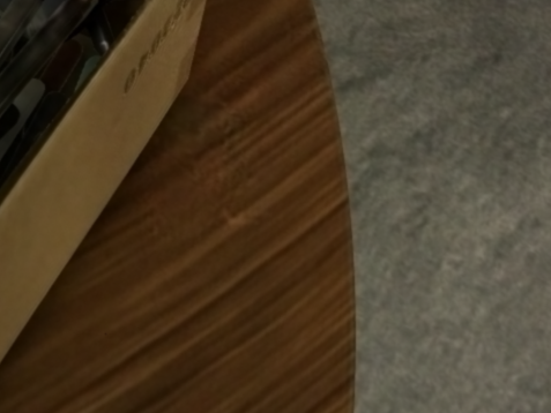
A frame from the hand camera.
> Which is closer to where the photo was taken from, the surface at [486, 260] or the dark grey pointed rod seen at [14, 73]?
The dark grey pointed rod seen at [14, 73].
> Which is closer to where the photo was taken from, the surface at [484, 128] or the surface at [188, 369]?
The surface at [188, 369].
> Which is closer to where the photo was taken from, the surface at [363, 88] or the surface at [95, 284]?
The surface at [95, 284].
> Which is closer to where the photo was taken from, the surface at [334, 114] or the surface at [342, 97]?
The surface at [334, 114].
